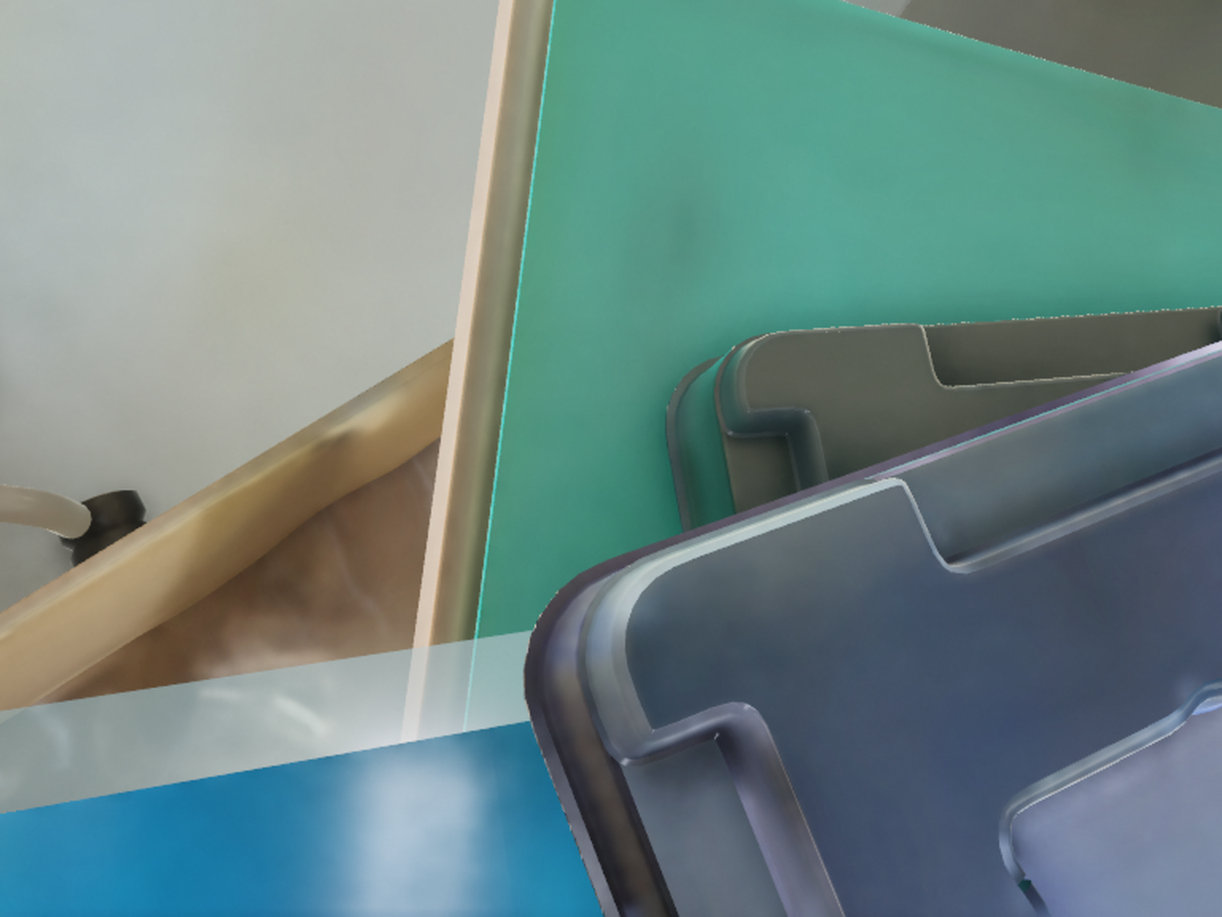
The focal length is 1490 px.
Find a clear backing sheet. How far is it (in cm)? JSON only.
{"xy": [487, 667], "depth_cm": 19.5}
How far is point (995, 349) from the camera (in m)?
0.221
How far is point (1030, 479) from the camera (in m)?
0.148
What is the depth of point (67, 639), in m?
0.603
